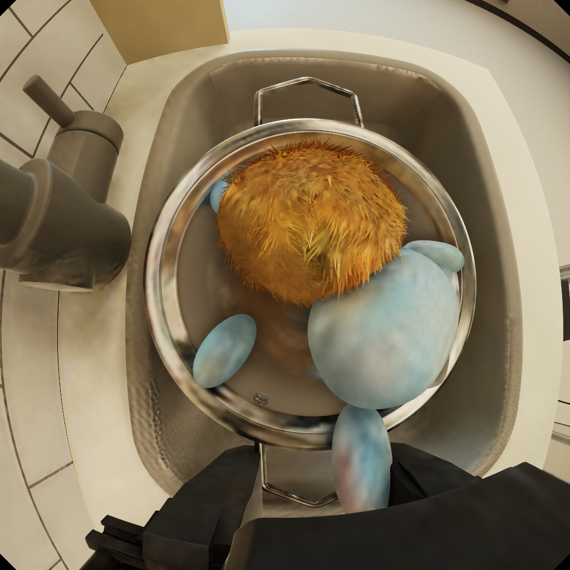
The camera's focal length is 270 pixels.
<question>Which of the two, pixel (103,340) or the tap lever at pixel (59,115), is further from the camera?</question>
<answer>pixel (103,340)</answer>
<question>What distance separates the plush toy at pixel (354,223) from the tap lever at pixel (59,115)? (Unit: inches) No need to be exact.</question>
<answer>4</answer>
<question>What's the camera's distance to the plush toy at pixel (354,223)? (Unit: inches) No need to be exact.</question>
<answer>2</answer>
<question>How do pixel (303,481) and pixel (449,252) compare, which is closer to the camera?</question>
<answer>pixel (449,252)</answer>
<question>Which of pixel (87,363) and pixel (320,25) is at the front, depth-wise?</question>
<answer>pixel (87,363)</answer>
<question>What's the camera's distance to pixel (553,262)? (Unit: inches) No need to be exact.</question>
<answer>4</answer>
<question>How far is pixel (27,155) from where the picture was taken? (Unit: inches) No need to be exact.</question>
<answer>3</answer>
